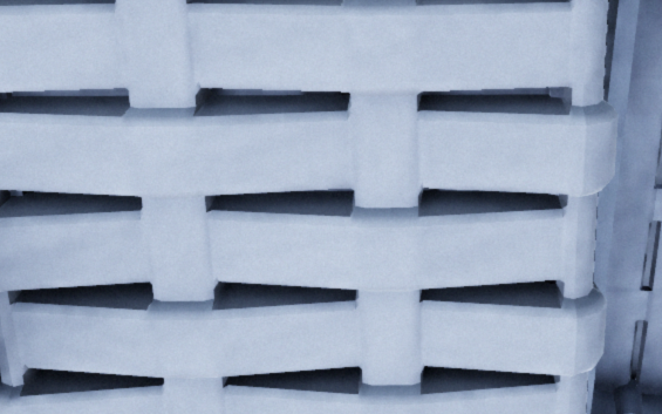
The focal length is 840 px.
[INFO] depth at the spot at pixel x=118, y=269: 78 millimeters
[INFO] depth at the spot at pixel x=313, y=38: 68 millimeters
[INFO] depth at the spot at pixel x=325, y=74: 68 millimeters
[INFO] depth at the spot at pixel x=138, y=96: 72 millimeters
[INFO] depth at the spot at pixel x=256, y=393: 81 millimeters
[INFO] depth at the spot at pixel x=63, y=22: 70 millimeters
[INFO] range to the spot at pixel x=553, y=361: 75 millimeters
